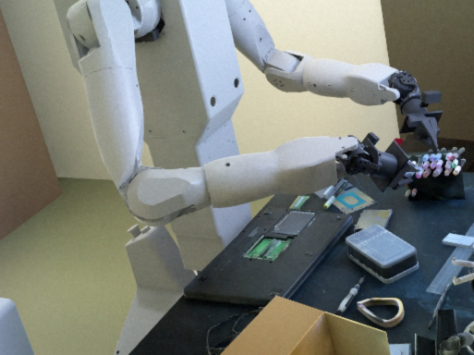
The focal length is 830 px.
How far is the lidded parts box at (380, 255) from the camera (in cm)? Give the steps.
Actual size ≈ 10.8 cm
Edge pixels: (368, 272), (395, 235)
Size in pixels = √((395 - 368)² + (272 - 235)²) = 46 px
Depth = focal length · actual size / size in pixels = 830 · 10.8 / 46 = 194.9 cm
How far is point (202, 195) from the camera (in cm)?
172.9
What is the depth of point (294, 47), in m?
3.62
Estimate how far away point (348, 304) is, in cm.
173.5
